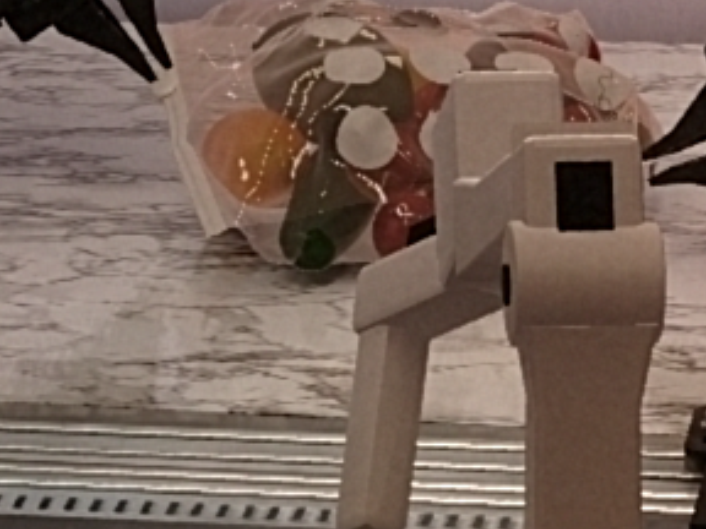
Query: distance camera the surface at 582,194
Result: approximately 2.41 m
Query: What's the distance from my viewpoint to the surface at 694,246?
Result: approximately 3.58 m
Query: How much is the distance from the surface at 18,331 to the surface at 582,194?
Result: approximately 1.05 m
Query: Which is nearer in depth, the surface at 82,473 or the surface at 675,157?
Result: the surface at 82,473
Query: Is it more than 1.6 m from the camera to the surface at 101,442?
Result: yes
